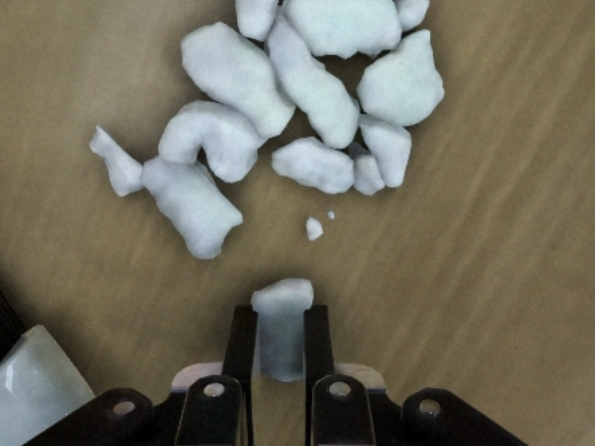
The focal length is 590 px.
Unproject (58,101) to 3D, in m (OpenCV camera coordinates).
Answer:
(-0.061, -0.031, 0.151)

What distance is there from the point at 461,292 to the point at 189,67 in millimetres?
98

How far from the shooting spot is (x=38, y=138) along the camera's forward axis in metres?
0.154

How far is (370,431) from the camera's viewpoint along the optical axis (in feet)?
0.378

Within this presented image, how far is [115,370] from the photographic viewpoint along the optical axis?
181 mm

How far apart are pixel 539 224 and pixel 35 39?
0.462 ft

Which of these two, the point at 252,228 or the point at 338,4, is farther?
the point at 252,228

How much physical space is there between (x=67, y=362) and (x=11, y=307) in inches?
1.00

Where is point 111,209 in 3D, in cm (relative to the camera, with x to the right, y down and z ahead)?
(-5.1, -0.4, 16.2)

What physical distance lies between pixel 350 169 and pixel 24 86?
0.085 m

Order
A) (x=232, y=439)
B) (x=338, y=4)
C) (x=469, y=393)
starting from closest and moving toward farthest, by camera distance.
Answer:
(x=232, y=439) < (x=338, y=4) < (x=469, y=393)

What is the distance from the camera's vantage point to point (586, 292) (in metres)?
0.173

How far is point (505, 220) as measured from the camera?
6.48 inches

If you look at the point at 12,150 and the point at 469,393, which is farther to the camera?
the point at 469,393

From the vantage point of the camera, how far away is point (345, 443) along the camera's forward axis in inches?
4.39

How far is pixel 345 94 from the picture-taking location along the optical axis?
0.475 ft

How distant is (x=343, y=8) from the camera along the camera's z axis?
5.38 inches

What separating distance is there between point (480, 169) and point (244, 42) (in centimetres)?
7.0

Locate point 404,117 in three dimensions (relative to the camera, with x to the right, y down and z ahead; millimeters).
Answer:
(26, -26, 144)

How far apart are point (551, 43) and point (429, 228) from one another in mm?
56

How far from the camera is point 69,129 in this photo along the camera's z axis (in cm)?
15.4

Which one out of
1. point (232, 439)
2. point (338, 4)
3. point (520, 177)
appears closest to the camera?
point (232, 439)

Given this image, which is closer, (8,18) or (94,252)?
(8,18)
